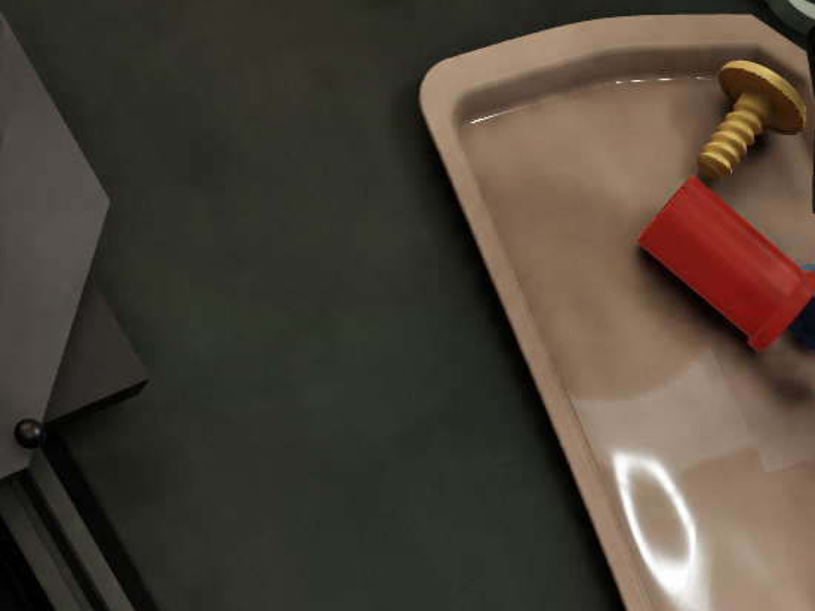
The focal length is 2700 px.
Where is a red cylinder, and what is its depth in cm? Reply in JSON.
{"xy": [723, 279], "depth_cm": 82.7}
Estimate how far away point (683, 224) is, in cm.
82.5
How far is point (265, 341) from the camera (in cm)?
77.9
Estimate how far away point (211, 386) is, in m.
0.765
